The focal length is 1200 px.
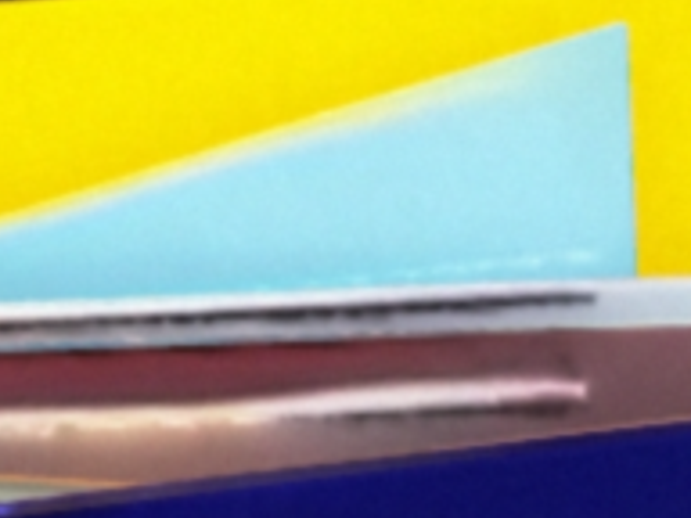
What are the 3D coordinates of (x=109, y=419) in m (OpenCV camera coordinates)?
(-0.019, 0.013, 0.101)

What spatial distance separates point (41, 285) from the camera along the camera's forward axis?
117 millimetres

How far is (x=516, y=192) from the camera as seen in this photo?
0.385 feet

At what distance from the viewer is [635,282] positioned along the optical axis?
116 millimetres

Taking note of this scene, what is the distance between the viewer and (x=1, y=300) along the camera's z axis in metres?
0.117

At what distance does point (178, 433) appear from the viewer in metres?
0.102

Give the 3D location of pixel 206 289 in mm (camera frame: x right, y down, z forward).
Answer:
(-13, 3, 118)

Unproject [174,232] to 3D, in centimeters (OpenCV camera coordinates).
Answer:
(-1.6, -0.3, 11.6)

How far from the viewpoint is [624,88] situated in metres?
0.116

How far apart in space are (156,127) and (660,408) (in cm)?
6.6

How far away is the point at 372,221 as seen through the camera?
0.117m

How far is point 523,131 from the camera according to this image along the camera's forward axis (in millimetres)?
116

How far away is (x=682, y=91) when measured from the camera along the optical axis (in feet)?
0.465
